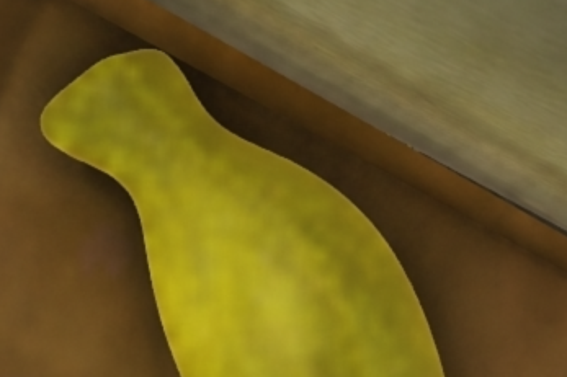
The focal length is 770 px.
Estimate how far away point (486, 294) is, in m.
0.109
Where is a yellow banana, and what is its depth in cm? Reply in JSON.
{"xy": [283, 292], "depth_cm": 7.2}
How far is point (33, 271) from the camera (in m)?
0.094
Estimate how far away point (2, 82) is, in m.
0.091
